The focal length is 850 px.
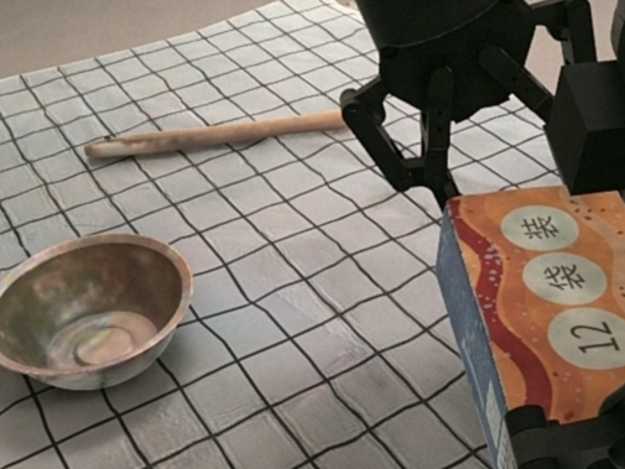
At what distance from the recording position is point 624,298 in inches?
15.26

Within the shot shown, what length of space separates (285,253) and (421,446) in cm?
20.6

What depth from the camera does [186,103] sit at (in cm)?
83.5

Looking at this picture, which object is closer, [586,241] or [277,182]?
[586,241]

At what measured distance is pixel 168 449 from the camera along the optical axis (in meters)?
0.487

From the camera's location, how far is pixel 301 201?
0.683 meters

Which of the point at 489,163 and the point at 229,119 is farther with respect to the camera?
the point at 229,119

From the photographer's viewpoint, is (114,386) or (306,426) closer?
(306,426)

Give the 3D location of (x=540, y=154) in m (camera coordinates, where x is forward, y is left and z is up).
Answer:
(0.702, -0.190, 0.067)

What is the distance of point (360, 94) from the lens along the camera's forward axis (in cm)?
44.7

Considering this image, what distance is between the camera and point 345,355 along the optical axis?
1.759 feet

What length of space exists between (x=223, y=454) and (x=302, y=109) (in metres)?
0.408

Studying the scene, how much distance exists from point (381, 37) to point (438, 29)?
0.032 meters

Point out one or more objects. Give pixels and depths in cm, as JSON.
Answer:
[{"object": "bowl", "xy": [116, 286], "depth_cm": 59.5}, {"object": "wooden stick", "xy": [306, 123], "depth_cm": 75.9}]

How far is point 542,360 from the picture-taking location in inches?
14.15

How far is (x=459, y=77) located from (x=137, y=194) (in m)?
0.355

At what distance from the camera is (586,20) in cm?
42.3

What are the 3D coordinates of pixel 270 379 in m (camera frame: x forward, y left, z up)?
(0.526, 0.026, -0.090)
